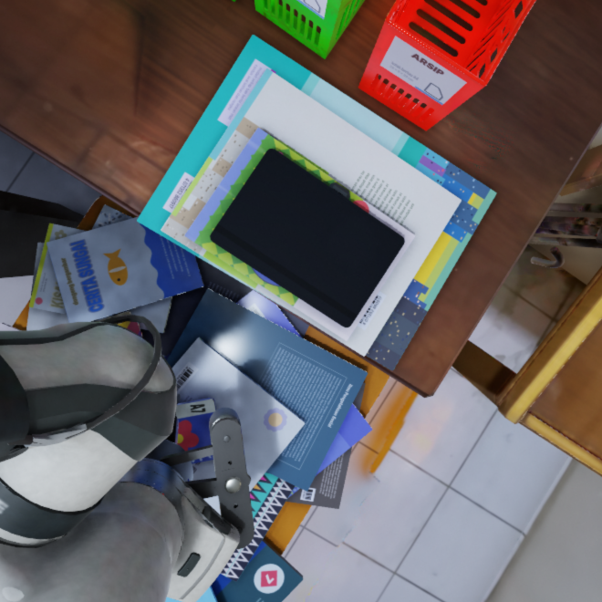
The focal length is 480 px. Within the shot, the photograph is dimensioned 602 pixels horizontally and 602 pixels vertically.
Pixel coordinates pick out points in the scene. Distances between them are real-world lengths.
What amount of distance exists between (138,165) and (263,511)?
0.46 m

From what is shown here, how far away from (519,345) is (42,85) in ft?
4.43

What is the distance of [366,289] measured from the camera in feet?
1.33

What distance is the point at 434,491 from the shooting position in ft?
4.68

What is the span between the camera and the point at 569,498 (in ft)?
4.43

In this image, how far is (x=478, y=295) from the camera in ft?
1.49

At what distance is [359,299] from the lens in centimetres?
40.8

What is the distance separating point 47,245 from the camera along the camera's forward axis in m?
0.62

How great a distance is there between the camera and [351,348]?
0.44 meters

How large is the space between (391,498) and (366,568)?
21.4 centimetres

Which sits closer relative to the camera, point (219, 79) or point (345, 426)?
point (219, 79)

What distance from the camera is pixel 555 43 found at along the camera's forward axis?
43.0cm

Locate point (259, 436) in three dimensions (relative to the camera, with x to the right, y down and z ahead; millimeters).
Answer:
(-48, 168, 629)

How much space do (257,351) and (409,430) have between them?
2.989ft

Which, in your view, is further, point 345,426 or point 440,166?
point 345,426

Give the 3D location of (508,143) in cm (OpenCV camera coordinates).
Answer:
(20.5, -15.5, 43.8)
